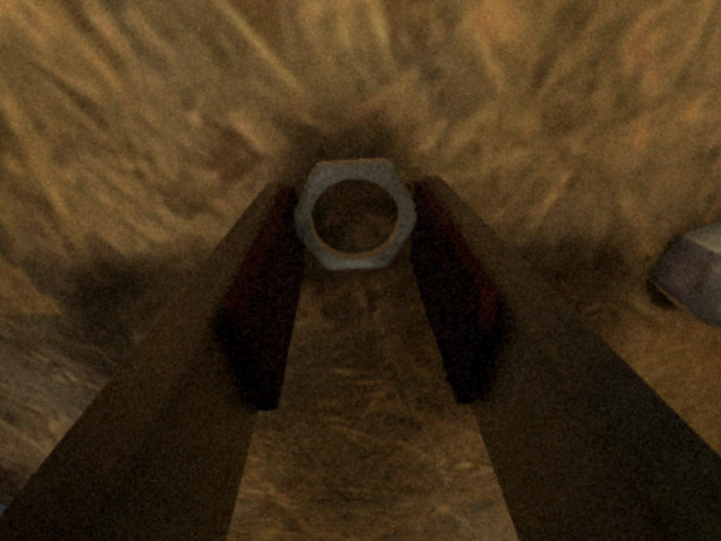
- camera to the spot at 485,72 distance pls
- 8.0 cm
- Of the spot at 337,407 and the spot at 223,255, which one is farther from the camera?
- the spot at 337,407
- Roughly how far is the silver lock nut at 368,167 from the spot at 303,333 in the actual scene?
- 7.6 cm
